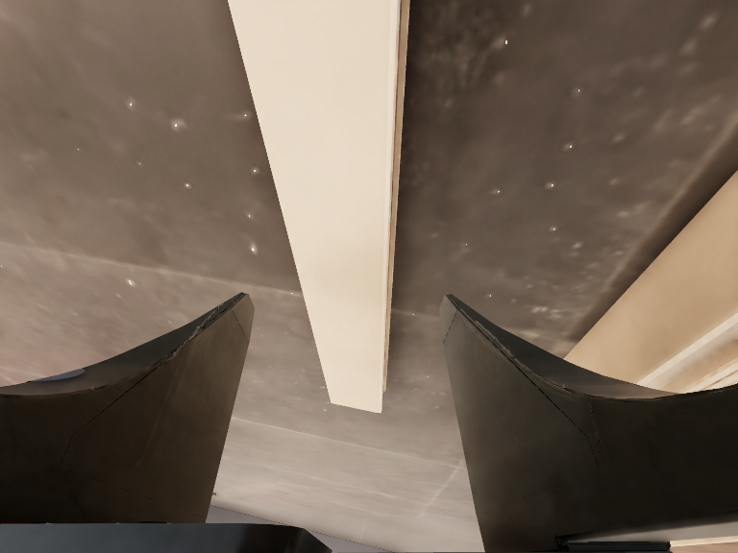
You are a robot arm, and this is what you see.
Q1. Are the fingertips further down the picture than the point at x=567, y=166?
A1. Yes.

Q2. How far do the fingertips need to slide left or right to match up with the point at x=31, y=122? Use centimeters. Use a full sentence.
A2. The side offset from the fingertips to the point at x=31, y=122 works out to 12.1 centimeters left.

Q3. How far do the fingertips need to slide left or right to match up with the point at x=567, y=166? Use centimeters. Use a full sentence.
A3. The side offset from the fingertips to the point at x=567, y=166 works out to 6.9 centimeters right.

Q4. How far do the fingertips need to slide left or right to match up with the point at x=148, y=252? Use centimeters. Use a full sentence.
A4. The side offset from the fingertips to the point at x=148, y=252 works out to 10.8 centimeters left.

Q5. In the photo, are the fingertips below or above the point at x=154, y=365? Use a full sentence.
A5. In the photo, the fingertips are above the point at x=154, y=365.

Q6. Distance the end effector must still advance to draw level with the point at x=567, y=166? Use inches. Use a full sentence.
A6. In the pointing direction, the distance still to close between the jaws and the point at x=567, y=166 is 0.6 inches.

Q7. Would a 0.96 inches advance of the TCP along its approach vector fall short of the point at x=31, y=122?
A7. yes

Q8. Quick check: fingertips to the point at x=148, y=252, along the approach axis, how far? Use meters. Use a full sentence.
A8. Along the tool axis, the point at x=148, y=252 sits beyond the tool tip by 0.054 meters.

